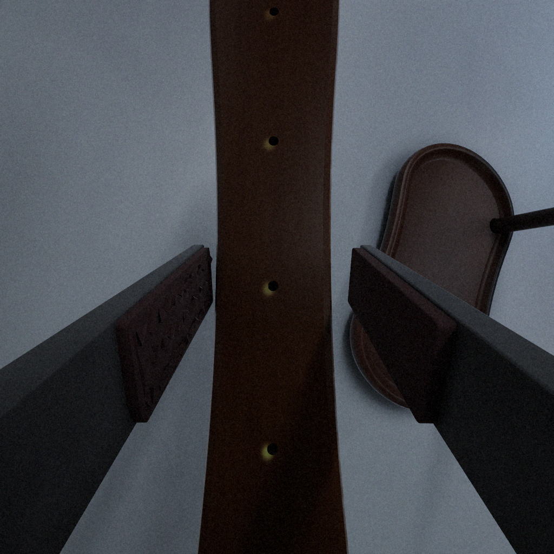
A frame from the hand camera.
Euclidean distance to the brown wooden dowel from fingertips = 0.269 m.
